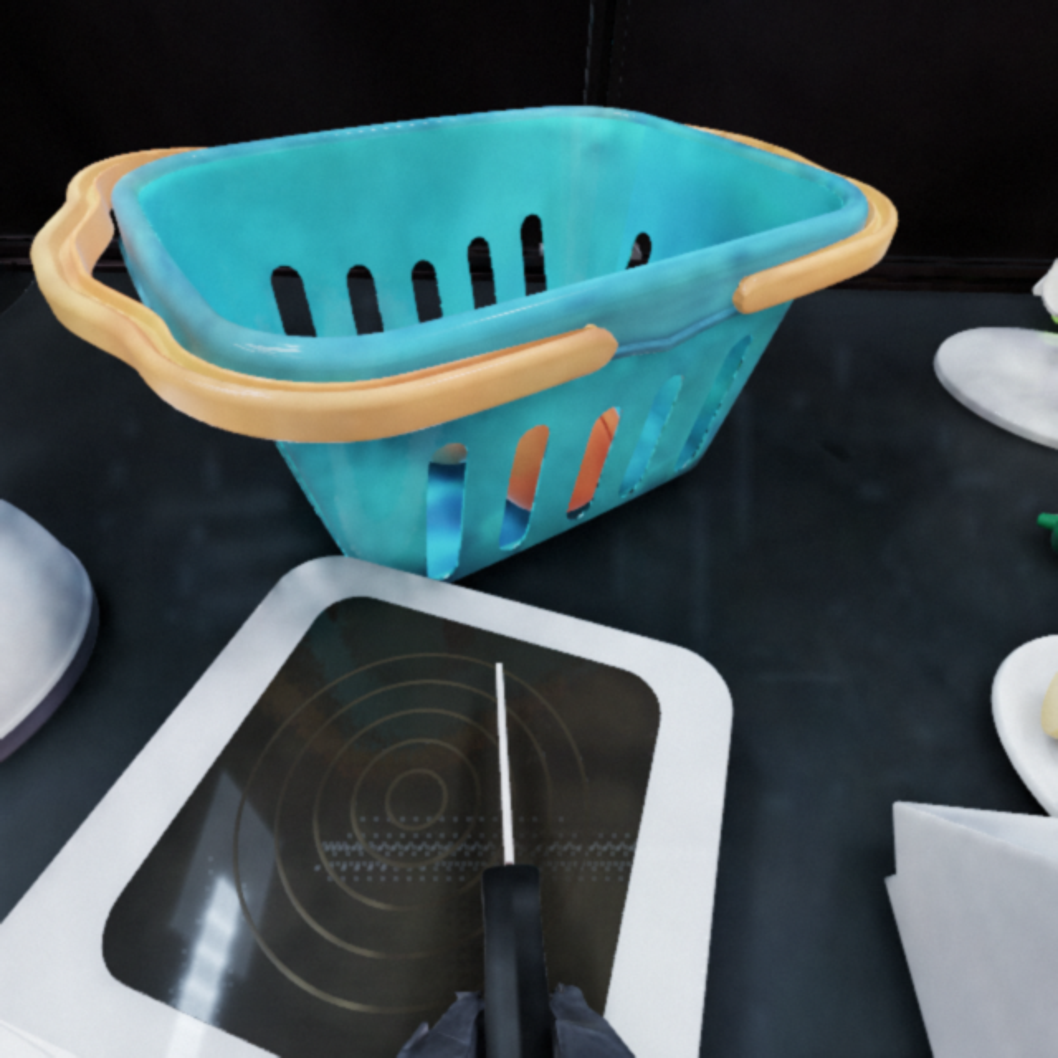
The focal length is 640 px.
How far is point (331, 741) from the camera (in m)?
0.176
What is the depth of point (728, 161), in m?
0.275
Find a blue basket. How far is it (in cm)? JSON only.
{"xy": [359, 394], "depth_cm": 13.6}
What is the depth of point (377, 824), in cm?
16.1
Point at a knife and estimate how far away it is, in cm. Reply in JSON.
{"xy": [508, 994], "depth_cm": 10.9}
